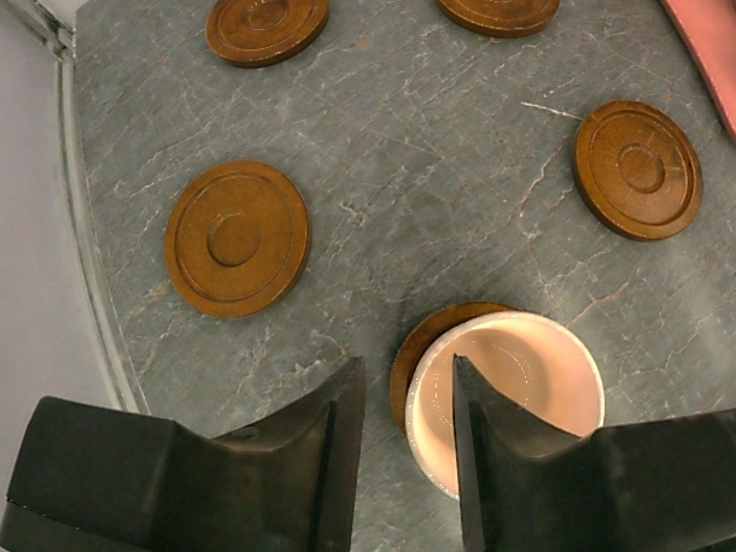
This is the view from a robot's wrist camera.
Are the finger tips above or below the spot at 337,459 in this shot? above
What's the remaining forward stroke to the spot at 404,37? 26.6cm
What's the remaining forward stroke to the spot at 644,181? 16.2cm
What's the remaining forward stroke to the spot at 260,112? 21.8cm
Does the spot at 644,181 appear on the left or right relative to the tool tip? right
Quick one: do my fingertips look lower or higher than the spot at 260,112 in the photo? lower
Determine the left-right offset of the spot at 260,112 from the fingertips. left 10.9cm
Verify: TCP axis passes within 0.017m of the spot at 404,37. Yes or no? no
